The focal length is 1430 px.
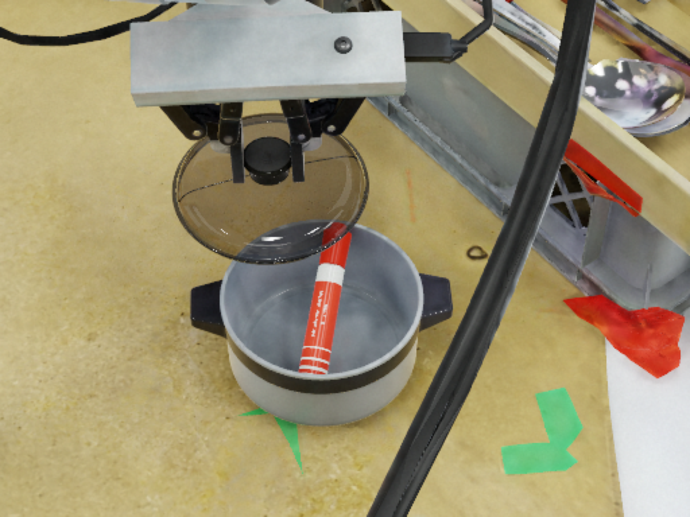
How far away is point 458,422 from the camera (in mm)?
886

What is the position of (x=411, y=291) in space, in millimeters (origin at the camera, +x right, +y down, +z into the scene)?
(42, 21, 896)

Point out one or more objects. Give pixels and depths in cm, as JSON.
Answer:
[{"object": "red marker", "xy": [328, 279], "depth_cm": 89.0}, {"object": "dark utensil", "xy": [665, 43], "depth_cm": 92.3}]

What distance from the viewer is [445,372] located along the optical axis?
312 mm

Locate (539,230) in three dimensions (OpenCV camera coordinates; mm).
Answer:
(131, -19, 957)

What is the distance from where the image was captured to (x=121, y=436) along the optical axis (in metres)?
0.879

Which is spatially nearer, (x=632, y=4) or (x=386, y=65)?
(x=386, y=65)

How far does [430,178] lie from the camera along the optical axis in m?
1.020

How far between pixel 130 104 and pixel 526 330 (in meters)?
0.351

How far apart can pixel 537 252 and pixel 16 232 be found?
1.176 feet

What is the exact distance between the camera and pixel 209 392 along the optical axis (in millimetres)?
900

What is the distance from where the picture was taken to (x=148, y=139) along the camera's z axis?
104.5cm

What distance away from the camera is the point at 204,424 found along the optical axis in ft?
2.902

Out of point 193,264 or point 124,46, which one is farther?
point 124,46

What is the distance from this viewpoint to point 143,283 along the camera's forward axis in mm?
957

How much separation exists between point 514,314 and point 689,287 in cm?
11.4

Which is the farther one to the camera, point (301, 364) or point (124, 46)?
point (124, 46)

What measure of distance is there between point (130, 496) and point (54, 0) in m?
0.468
